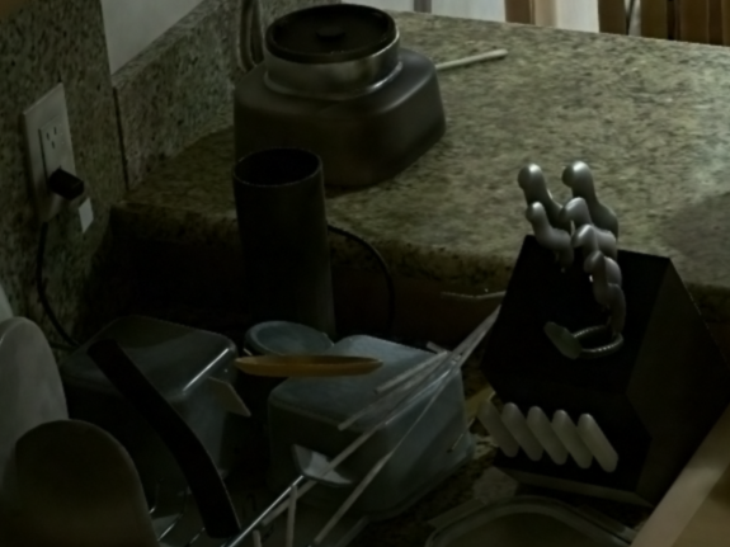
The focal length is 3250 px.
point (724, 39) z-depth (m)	3.7
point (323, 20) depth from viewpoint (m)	3.1
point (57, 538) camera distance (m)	2.5
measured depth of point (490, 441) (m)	2.8
